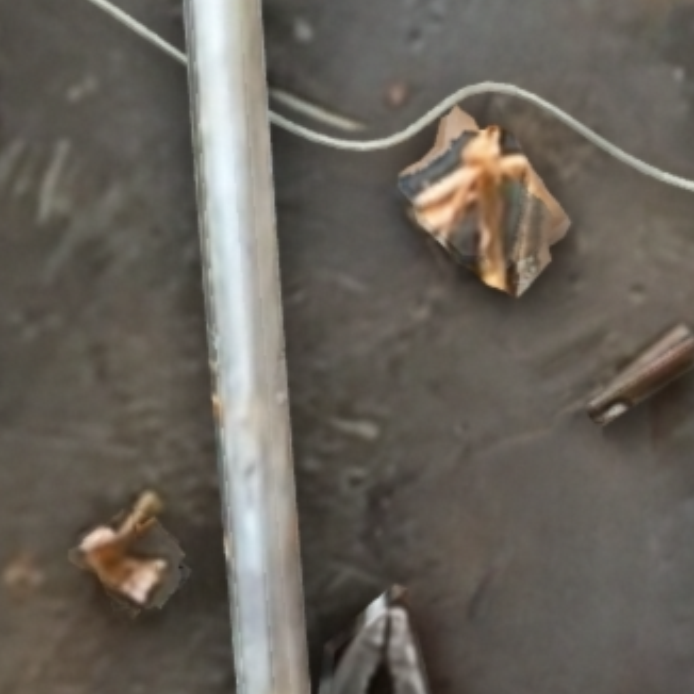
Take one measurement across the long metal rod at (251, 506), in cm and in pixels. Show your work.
Physical size ~ 1.4 cm
Edges: (221, 509), (295, 504)
Size in the image = sqrt((295 - 221)**2 + (509 - 504)**2) = 74 px
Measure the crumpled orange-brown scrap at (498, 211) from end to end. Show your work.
Physical size ~ 3.3 cm
Edges: (433, 146), (549, 262)
Size in the image = sqrt((549 - 433)**2 + (262 - 146)**2) = 164 px
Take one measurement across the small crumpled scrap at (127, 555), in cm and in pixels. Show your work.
Physical size ~ 1.9 cm
Edges: (102, 526), (167, 600)
Size in the image = sqrt((167 - 102)**2 + (600 - 526)**2) = 98 px
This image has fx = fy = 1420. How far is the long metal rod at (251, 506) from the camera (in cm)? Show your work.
Distance from the camera = focal length * physical size / size in the image = 1420 * 1.4 / 74 = 26.9 cm
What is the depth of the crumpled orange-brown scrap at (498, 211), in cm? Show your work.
Distance from the camera = focal length * physical size / size in the image = 1420 * 3.3 / 164 = 28.6 cm
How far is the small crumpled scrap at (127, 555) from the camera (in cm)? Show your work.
Distance from the camera = focal length * physical size / size in the image = 1420 * 1.9 / 98 = 27.5 cm
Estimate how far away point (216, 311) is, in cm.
25.8
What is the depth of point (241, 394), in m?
0.26
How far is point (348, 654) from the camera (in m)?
0.28
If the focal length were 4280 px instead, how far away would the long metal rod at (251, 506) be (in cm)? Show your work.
Distance from the camera = focal length * physical size / size in the image = 4280 * 1.4 / 74 = 81.0 cm
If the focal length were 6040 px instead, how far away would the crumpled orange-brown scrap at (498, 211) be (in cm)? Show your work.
Distance from the camera = focal length * physical size / size in the image = 6040 * 3.3 / 164 = 121.5 cm
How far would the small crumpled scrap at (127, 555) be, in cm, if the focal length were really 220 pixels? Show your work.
Distance from the camera = focal length * physical size / size in the image = 220 * 1.9 / 98 = 4.3 cm
